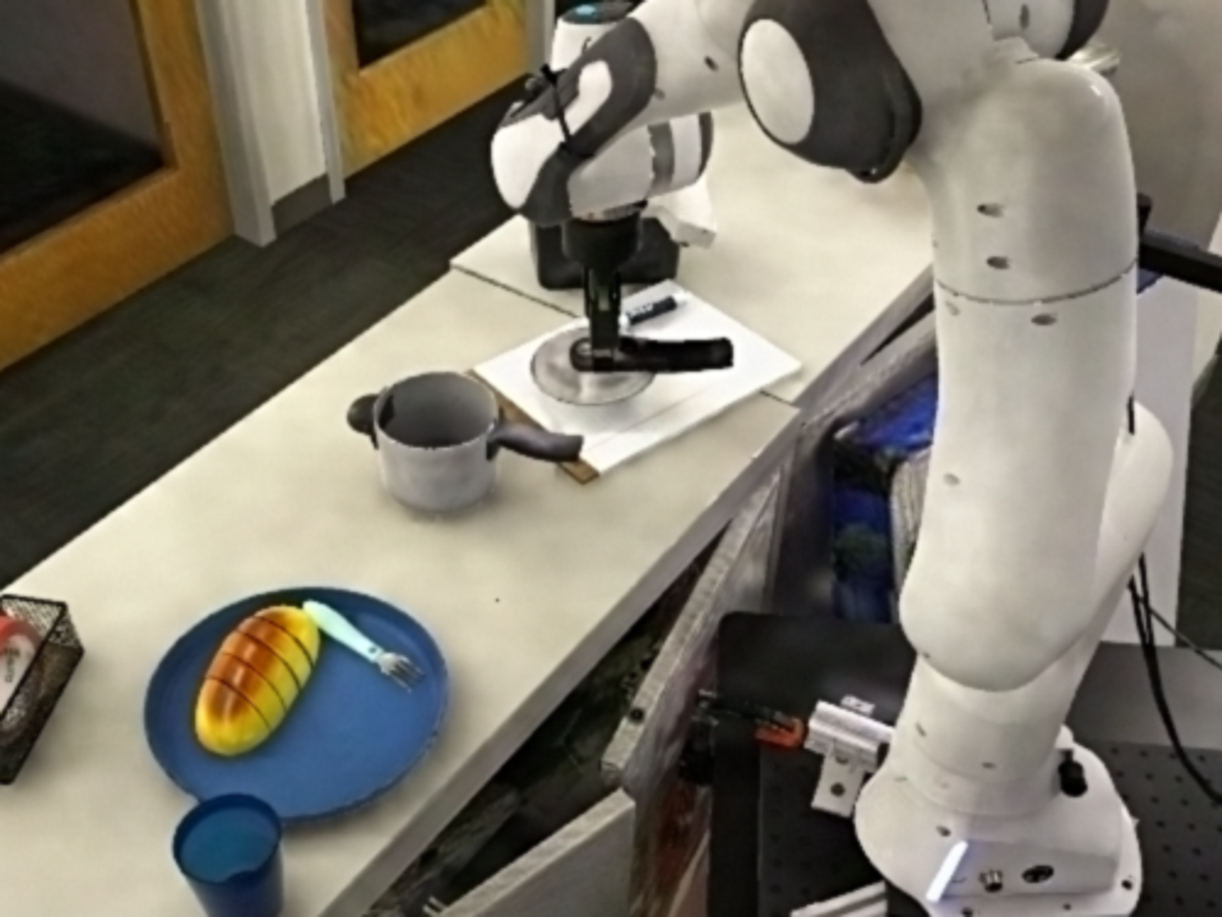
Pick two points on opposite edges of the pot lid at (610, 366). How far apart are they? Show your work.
Actual span ~ 20.4 cm
Edges: (530, 366), (730, 366)
Apparent span = 730 - 530 = 200 px
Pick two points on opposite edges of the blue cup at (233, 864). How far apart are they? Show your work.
Actual span ~ 6.7 cm
Edges: (191, 886), (280, 841)
Apparent span = sqrt((280 - 191)**2 + (886 - 841)**2) = 100 px
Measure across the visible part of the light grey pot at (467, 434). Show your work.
Actual span ~ 12.8 cm
Edges: (440, 371), (492, 491)
Apparent span = sqrt((492 - 440)**2 + (491 - 371)**2) = 131 px
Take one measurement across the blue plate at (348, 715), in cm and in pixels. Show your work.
Actual span ~ 24.5 cm
Edges: (159, 664), (434, 738)
Apparent span = sqrt((434 - 159)**2 + (738 - 664)**2) = 285 px
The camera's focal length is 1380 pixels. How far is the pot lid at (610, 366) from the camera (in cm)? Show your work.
Depth = focal length * actual span / apparent span = 1380 * 20.4 / 200 = 140.8 cm
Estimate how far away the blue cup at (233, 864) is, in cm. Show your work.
Depth = focal length * actual span / apparent span = 1380 * 6.7 / 100 = 92.5 cm
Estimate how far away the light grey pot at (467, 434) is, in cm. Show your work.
Depth = focal length * actual span / apparent span = 1380 * 12.8 / 131 = 134.8 cm
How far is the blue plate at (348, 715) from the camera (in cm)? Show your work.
Depth = focal length * actual span / apparent span = 1380 * 24.5 / 285 = 118.6 cm
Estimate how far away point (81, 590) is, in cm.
125.1
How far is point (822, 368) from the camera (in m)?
1.486
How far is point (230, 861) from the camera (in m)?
1.025
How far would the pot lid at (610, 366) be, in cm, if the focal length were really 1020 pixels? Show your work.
Depth = focal length * actual span / apparent span = 1020 * 20.4 / 200 = 104.0 cm
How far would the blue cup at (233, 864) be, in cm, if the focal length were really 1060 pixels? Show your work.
Depth = focal length * actual span / apparent span = 1060 * 6.7 / 100 = 71.0 cm
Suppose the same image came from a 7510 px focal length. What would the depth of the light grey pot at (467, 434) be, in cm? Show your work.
Depth = focal length * actual span / apparent span = 7510 * 12.8 / 131 = 733.8 cm
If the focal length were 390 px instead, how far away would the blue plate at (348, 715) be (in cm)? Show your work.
Depth = focal length * actual span / apparent span = 390 * 24.5 / 285 = 33.5 cm
